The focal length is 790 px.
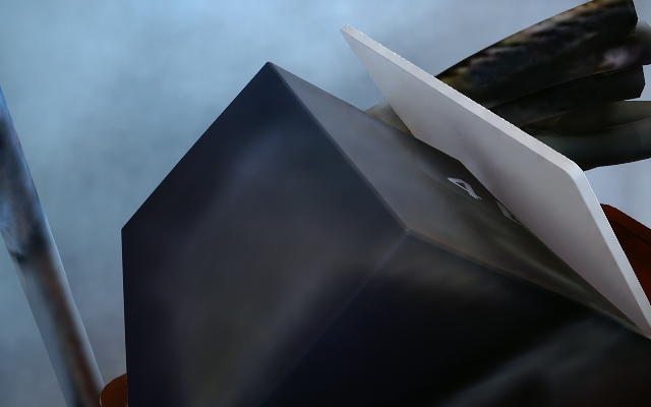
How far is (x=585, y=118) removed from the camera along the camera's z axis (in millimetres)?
521

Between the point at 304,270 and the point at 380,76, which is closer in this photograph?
the point at 304,270

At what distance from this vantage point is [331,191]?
11.63 inches

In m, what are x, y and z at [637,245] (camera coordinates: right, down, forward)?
(0.192, 0.026, 0.487)

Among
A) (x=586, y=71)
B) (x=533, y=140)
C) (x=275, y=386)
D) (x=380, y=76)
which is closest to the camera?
(x=275, y=386)

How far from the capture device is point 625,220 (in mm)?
499

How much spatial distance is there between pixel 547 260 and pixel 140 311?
177 millimetres

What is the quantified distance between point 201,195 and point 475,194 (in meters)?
0.124

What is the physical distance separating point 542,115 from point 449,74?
0.229 feet

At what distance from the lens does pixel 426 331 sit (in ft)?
0.977

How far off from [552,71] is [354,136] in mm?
207

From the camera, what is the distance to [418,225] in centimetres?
28.1

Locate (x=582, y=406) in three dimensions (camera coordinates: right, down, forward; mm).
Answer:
(115, 91, 356)

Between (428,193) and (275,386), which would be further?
(428,193)

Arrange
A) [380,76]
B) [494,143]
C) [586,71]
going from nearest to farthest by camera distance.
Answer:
[494,143] → [380,76] → [586,71]

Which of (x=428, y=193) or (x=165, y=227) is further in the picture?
(x=165, y=227)

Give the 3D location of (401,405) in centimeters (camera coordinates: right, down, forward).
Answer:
(3.0, 8.0, 31.3)

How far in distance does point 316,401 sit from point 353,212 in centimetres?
7.3

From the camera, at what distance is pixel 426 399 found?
0.317 m

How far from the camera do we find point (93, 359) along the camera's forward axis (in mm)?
494

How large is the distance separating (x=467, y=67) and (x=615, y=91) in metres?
0.102

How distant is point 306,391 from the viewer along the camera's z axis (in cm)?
29.1

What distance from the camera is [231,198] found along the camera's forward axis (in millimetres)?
325
